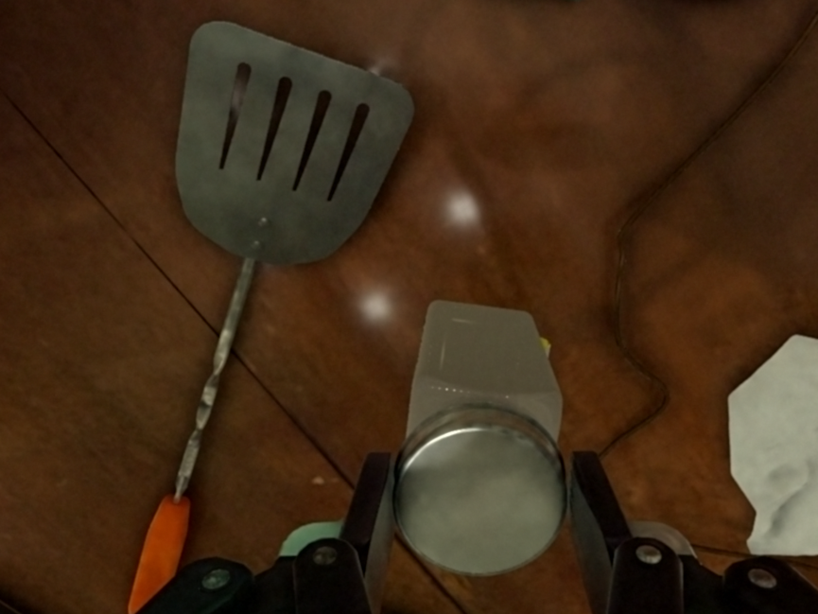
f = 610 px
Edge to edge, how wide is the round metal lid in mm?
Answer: about 42 millimeters
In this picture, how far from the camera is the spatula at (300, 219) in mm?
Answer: about 229 millimeters
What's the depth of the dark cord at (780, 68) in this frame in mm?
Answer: about 217 millimeters
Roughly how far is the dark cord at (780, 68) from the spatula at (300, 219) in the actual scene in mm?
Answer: about 183 millimeters
